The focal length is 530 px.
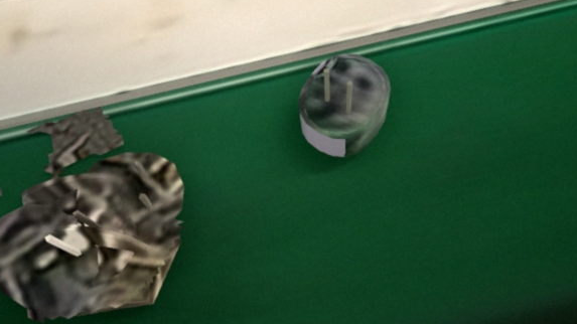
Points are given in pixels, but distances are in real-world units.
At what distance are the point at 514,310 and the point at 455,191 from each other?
3.4cm

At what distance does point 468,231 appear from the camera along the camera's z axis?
5.60 inches

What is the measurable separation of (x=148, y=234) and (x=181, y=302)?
0.067ft

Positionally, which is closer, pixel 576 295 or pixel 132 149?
pixel 576 295

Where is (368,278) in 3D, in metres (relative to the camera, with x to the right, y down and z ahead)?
(0.021, 0.031, 0.140)

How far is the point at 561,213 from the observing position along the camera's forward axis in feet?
0.47

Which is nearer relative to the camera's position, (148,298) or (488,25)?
(148,298)

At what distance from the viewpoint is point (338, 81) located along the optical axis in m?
0.15

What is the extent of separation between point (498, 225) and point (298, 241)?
0.179 feet

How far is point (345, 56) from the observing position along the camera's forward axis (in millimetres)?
150

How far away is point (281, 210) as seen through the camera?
5.86 inches

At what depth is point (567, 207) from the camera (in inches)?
5.62

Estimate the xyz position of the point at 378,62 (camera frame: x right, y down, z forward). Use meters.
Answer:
(0.028, -0.031, 0.165)

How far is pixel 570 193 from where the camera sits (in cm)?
14.4

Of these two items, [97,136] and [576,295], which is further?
[97,136]

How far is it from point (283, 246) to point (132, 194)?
4.2cm

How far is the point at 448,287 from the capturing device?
137mm

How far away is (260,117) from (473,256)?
2.86 inches

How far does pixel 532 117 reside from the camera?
154mm

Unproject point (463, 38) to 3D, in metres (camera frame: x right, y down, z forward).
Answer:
(0.056, -0.039, 0.166)
